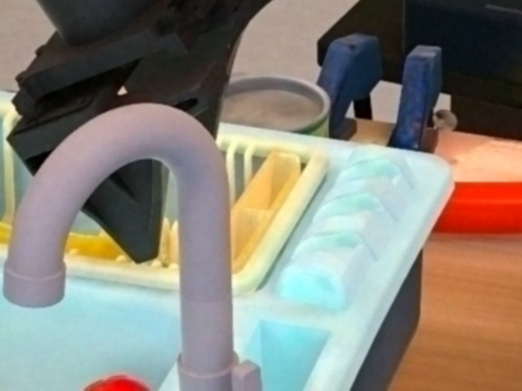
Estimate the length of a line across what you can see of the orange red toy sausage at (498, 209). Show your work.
Real size ≈ 2.6 cm
Edge pixels: (498, 182), (498, 234)
Size in the image = 234 − 182 = 52 px
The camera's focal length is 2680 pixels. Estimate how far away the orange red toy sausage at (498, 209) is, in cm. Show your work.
Distance from the camera = focal length × real size / size in the image = 2680 × 2.6 / 52 = 134.0 cm
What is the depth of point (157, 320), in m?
1.148
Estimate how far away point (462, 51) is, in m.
1.710
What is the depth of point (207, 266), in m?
0.953
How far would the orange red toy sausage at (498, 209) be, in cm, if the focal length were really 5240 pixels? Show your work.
Distance from the camera = focal length × real size / size in the image = 5240 × 2.6 / 52 = 262.0 cm
